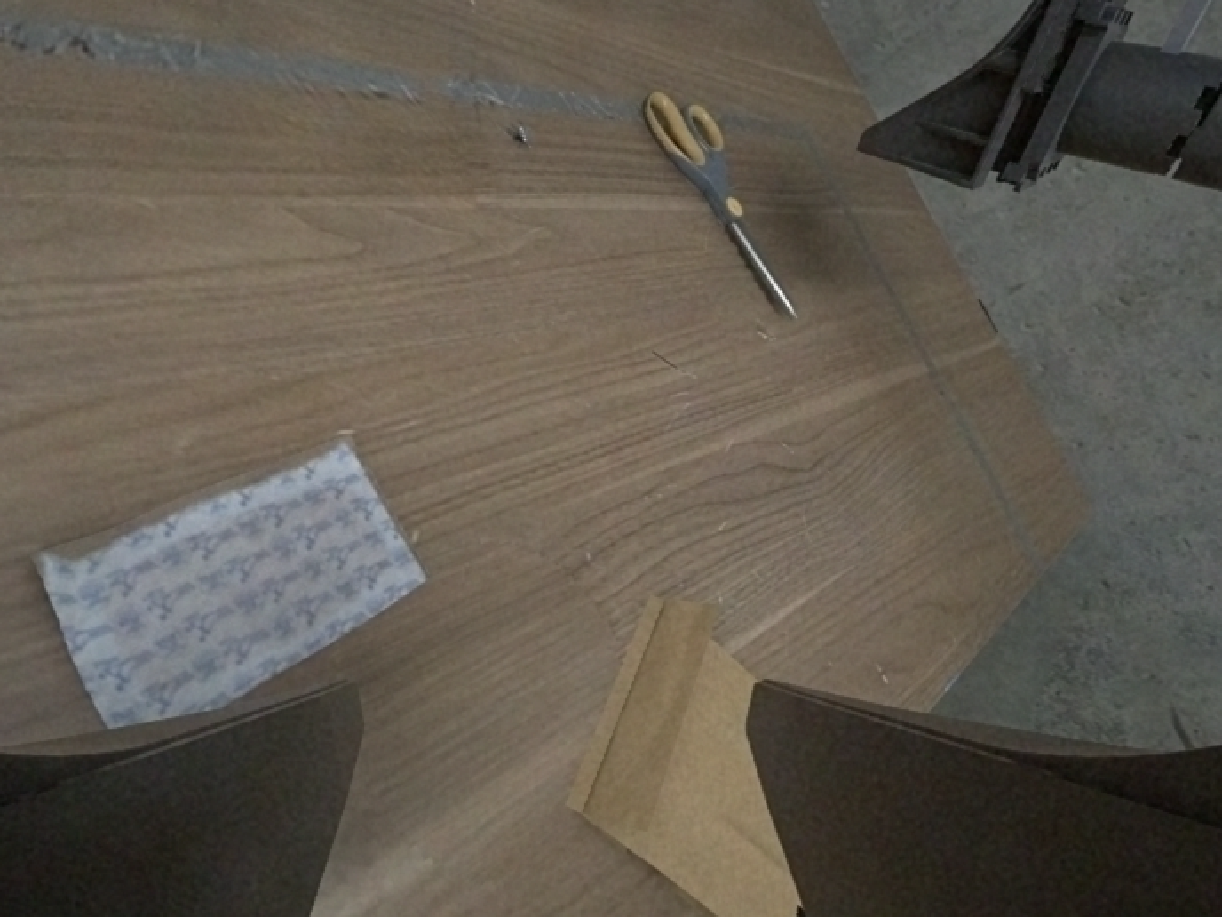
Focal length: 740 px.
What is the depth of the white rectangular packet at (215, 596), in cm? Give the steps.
Real span ≈ 12.2 cm
Edges: (69, 653), (401, 525)
Span in pixels = √((401 - 69)² + (653 - 525)²) = 356 px
Depth = focal length · real span / span in pixels = 740 · 12.2 / 356 = 25.4 cm
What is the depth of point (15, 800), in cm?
4.6
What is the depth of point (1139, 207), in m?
0.74
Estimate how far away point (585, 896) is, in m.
0.30
